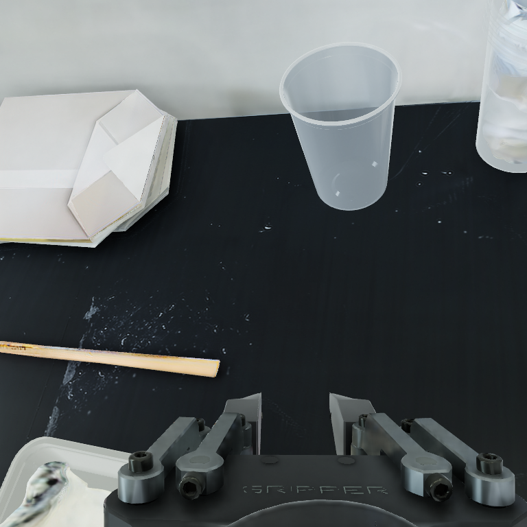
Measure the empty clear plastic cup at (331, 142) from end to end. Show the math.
Real size ≈ 12.3 cm
Edges: (323, 201), (346, 41)
Size in the image = √((346 - 323)² + (201 - 41)²) = 162 px
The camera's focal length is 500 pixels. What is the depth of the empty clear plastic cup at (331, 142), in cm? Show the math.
Distance = focal length · real size / size in the image = 500 · 12.3 / 162 = 38.0 cm
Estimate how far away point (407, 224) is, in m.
0.41
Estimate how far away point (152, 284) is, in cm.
42.5
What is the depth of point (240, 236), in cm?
43.4
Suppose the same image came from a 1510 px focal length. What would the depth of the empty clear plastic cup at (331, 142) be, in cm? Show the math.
Distance = focal length · real size / size in the image = 1510 · 12.3 / 162 = 114.6 cm
